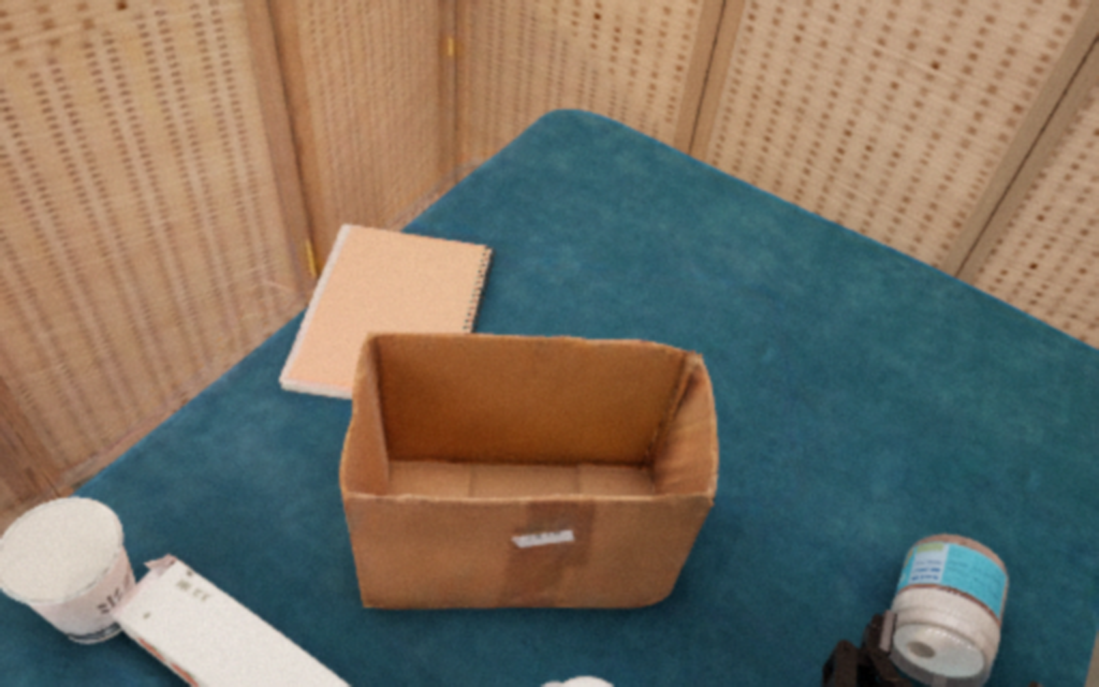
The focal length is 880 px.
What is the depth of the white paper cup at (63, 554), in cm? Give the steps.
Physical size ≈ 8.3 cm
Opposite edges: (15, 521), (123, 596)
Size in the image = √((123 - 15)² + (596 - 521)²) = 131 px
Depth = focal length · physical size / size in the image = 880 · 8.3 / 131 = 55.8 cm
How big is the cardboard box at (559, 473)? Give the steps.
Physical size ≈ 24.2 cm
Opposite edges: (339, 469), (716, 477)
Size in the image = √((716 - 339)² + (477 - 469)²) = 377 px
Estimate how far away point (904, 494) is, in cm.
73.5
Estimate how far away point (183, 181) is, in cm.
124.9
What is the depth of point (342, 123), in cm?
141.9
